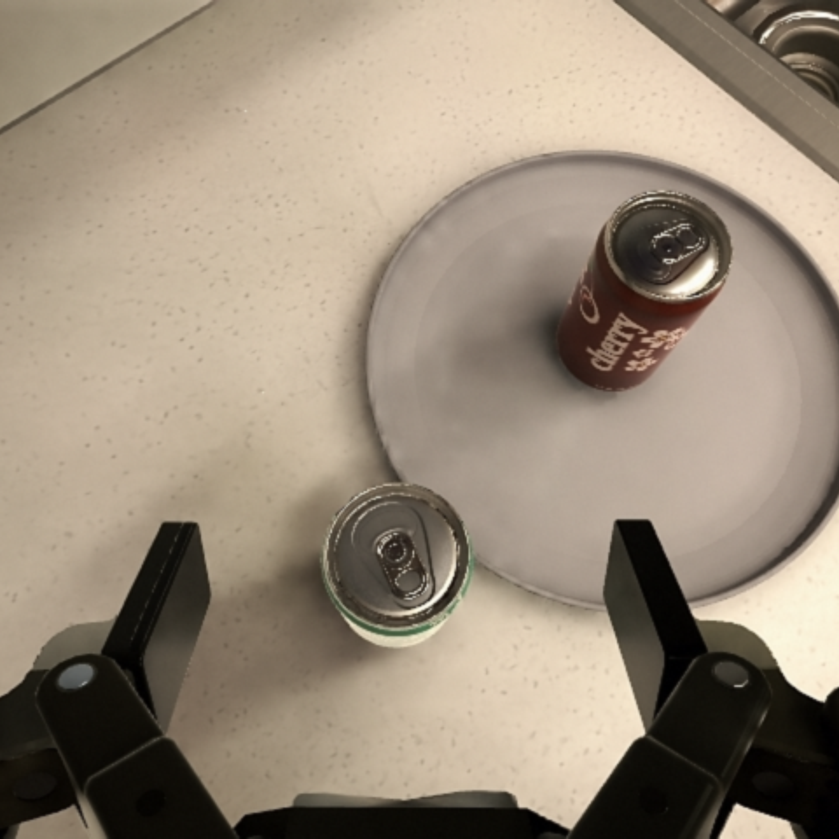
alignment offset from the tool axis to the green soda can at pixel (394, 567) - left 0.6 centimetres / down 7.9 centimetres
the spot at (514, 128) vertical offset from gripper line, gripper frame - up 3.0 centimetres
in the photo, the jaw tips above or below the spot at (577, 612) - above
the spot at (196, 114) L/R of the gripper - left
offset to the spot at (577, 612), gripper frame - right 8.2 centimetres / down 16.3 centimetres / forward 14.1 centimetres
